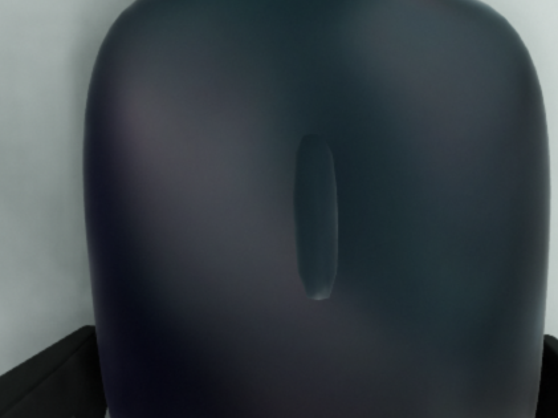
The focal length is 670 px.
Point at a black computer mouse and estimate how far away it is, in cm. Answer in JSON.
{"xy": [411, 203], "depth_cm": 8.0}
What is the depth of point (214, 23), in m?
0.08
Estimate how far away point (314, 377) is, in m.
0.09
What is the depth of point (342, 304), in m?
0.08
